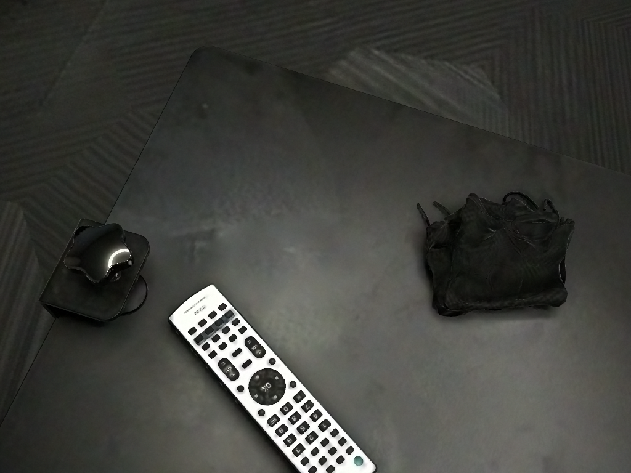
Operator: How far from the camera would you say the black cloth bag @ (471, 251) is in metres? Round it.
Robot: 0.58
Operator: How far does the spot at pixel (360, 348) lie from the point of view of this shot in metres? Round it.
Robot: 0.56
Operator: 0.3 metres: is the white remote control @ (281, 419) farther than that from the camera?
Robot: Yes
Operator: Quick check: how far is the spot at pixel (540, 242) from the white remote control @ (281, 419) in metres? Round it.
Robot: 0.27
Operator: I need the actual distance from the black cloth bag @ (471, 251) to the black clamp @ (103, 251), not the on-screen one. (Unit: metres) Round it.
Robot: 0.31
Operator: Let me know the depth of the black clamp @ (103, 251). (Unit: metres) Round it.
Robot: 0.48
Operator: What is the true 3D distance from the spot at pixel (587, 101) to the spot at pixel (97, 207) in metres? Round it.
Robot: 1.33
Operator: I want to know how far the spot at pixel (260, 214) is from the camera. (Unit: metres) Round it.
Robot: 0.61
